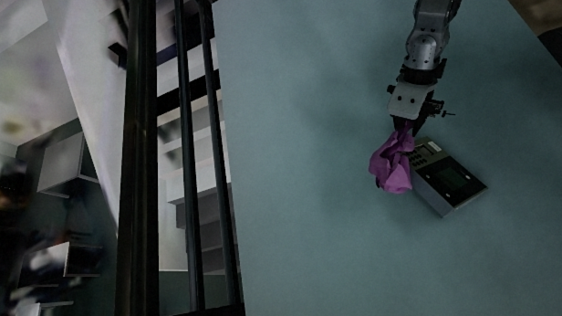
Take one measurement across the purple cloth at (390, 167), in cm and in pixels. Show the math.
Physical size ≈ 11.1 cm
Opposite edges: (389, 191), (393, 131)
Apparent size = √((393 − 389)² + (191 − 131)²) = 60 px
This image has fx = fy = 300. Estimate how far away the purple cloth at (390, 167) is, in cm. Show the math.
Distance = focal length × physical size ÷ apparent size = 300 × 11.1 ÷ 60 = 55.5 cm
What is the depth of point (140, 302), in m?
0.592
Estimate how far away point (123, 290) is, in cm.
58.4
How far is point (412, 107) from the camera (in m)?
0.489
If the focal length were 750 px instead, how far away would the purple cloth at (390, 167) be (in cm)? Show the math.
Distance = focal length × physical size ÷ apparent size = 750 × 11.1 ÷ 60 = 138.8 cm
